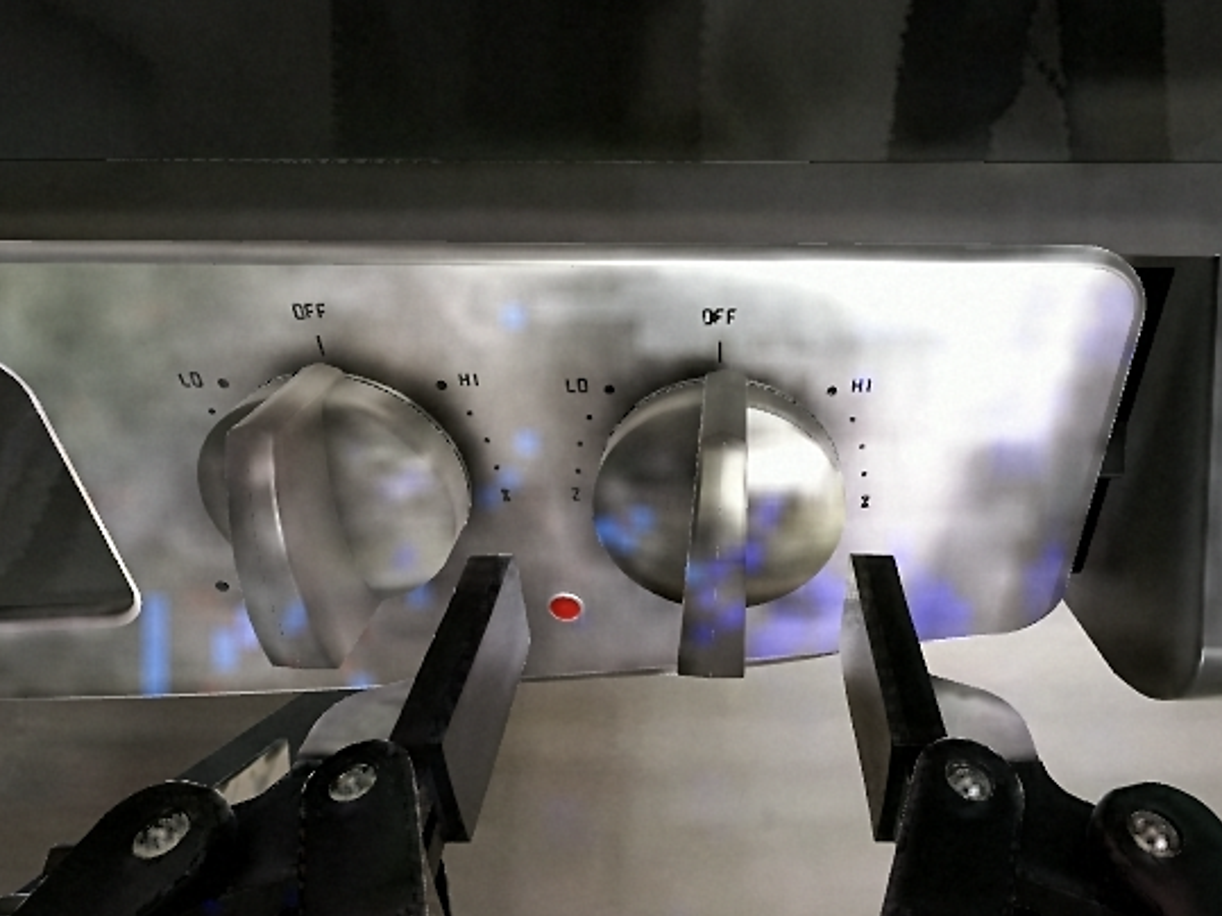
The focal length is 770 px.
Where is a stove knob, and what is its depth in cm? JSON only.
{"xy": [289, 477], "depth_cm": 13.3}
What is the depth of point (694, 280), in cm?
14.4
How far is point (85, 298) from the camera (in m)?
0.149
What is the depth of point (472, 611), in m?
0.116
